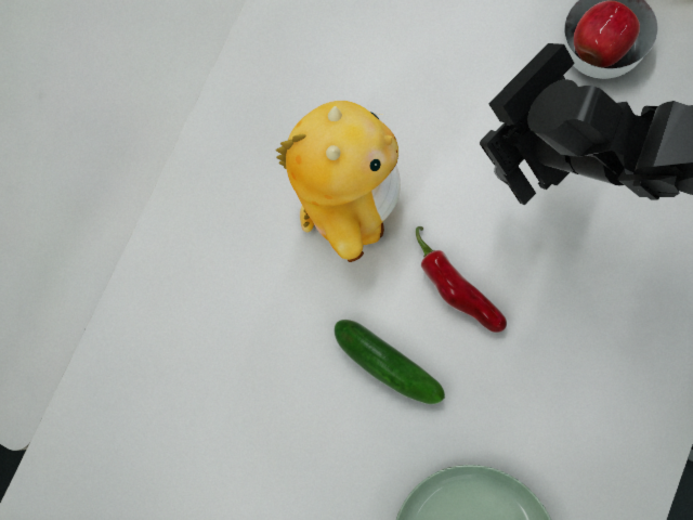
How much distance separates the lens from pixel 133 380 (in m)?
0.949

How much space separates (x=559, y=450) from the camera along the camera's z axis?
2.761 ft

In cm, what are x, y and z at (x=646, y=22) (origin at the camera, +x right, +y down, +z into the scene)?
(40.5, -32.0, 91.2)

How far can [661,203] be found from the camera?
886 mm

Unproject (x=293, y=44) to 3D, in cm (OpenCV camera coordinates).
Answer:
(-7.9, -32.5, 102.3)

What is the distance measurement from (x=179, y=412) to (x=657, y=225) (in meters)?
0.685

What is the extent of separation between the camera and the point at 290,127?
994mm

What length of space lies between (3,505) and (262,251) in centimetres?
50.2

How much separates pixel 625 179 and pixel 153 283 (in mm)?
649

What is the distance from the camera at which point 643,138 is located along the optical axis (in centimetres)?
64.0

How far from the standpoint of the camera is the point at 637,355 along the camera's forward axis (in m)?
0.851

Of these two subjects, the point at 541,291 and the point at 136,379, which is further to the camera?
the point at 136,379

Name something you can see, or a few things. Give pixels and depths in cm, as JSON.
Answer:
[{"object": "red chili pepper", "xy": [439, 267], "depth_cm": 86.7}, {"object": "red apple", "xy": [603, 33], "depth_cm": 86.9}, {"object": "green cucumber", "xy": [376, 349], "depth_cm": 85.7}, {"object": "orange toy dinosaur", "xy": [343, 186], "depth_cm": 75.5}]

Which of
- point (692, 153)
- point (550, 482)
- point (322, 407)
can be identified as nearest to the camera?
point (692, 153)

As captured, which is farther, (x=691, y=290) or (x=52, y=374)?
(x=52, y=374)

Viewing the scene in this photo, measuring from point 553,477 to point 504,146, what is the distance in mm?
411

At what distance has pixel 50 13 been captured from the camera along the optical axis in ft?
3.661

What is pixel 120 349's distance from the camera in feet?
3.156
